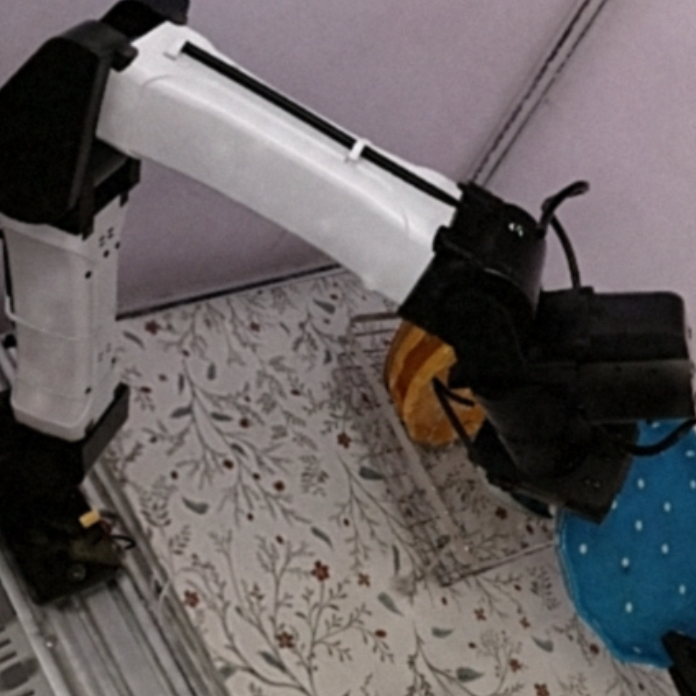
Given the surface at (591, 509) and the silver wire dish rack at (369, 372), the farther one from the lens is the silver wire dish rack at (369, 372).
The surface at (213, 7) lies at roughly 687 mm from the camera.
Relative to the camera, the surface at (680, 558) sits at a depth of 633 mm.
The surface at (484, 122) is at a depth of 1122 mm.
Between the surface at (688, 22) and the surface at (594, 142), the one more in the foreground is the surface at (688, 22).
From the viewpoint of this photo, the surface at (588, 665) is 829 mm away.
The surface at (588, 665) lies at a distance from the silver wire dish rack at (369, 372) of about 391 mm.
